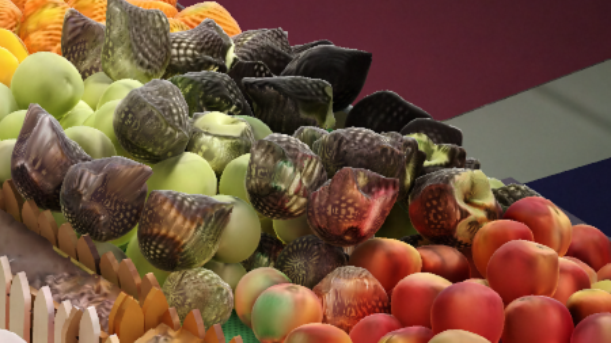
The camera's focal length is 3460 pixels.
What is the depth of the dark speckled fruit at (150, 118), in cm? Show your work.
Real size ≈ 8.8 cm
Edges: (136, 88), (169, 158)
Apparent size = √((169 - 136)² + (158 - 88)²) = 77 px
Distance = focal length × real size / apparent size = 3460 × 8.8 / 77 = 395.4 cm
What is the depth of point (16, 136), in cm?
384.1
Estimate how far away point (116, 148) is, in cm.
382.8
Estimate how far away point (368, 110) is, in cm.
407.7
